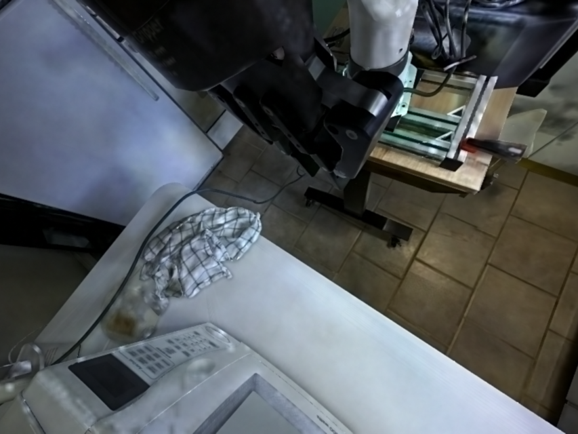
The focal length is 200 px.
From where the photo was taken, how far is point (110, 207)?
117.5 cm

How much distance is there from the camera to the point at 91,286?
64.8 centimetres

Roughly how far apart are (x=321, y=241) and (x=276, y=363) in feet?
2.822

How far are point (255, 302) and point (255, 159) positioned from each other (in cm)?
127.4

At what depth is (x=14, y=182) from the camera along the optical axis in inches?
34.56

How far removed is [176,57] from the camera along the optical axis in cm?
7.2

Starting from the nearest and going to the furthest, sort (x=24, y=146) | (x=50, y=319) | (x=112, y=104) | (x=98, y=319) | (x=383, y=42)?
(x=383, y=42) < (x=98, y=319) < (x=24, y=146) < (x=112, y=104) < (x=50, y=319)

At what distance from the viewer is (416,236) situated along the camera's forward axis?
1.115 metres

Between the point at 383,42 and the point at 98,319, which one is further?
the point at 98,319

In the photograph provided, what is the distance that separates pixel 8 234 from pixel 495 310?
2.493m

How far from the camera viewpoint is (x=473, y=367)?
877mm

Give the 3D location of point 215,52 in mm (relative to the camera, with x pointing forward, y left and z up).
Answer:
(69, 23, 53)

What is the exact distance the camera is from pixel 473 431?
328 millimetres

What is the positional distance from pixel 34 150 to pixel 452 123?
4.636ft

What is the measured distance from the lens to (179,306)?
55.4 cm

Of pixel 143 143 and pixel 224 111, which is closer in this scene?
pixel 143 143

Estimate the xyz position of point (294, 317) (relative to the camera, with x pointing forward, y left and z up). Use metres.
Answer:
(0.468, -0.019, -0.231)
